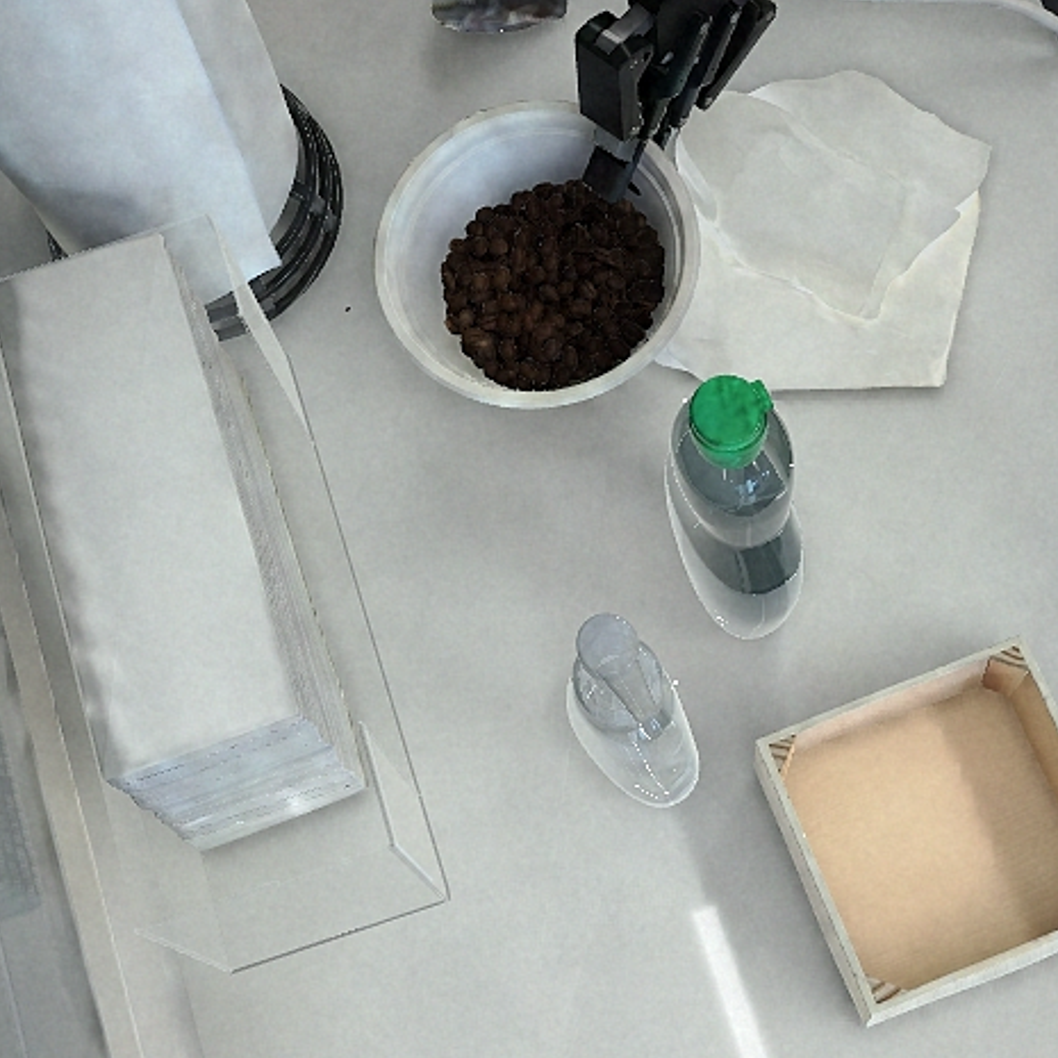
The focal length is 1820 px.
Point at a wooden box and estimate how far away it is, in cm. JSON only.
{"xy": [956, 767], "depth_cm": 87.1}
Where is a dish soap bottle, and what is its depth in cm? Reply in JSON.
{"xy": [738, 526], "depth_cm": 74.6}
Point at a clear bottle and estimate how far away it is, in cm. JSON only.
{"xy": [660, 747], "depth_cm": 79.8}
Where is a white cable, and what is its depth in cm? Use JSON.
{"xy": [1050, 17], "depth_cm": 96.8}
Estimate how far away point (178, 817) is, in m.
0.822
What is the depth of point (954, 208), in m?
0.958
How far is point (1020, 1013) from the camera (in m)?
0.841
